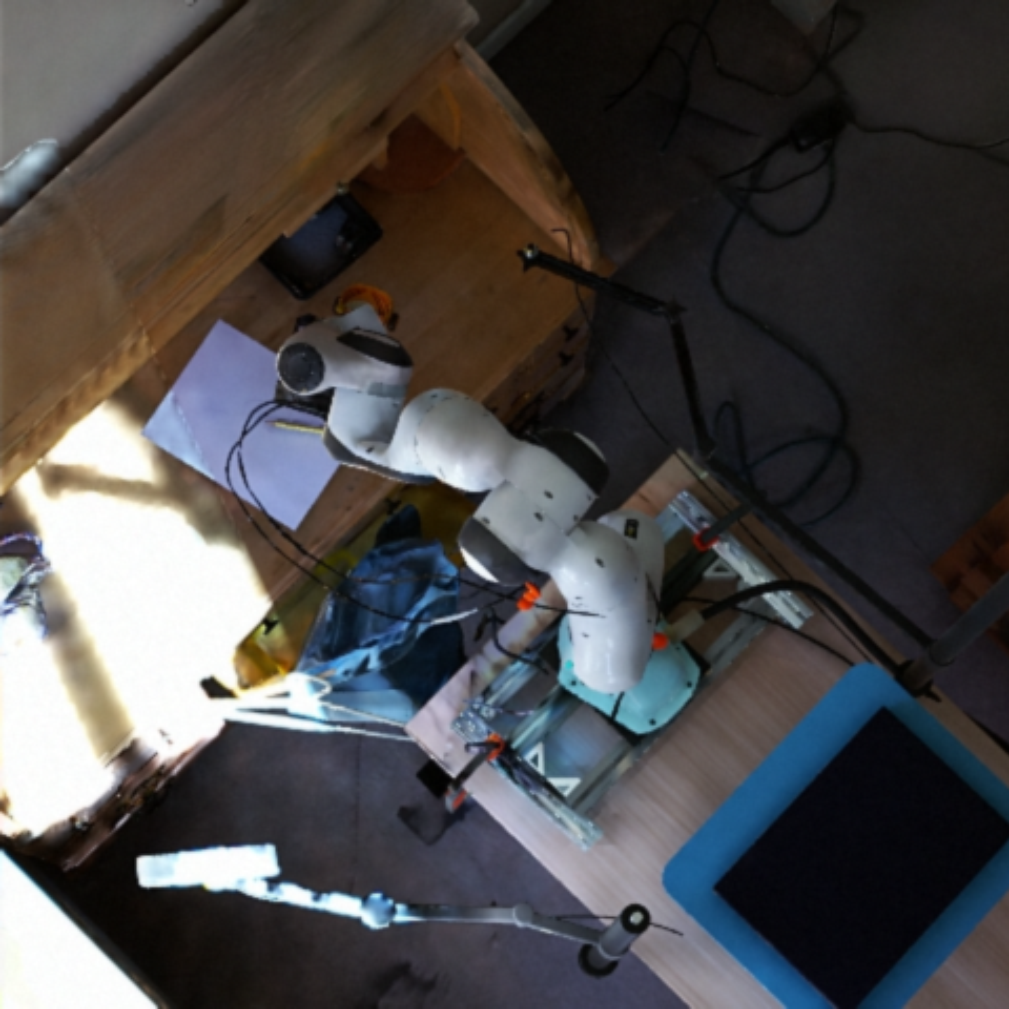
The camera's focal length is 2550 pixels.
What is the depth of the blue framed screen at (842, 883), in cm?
363.9
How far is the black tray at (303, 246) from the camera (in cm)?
394.9
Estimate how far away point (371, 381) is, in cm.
345.4
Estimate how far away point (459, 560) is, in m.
3.884
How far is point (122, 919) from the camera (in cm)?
447.3
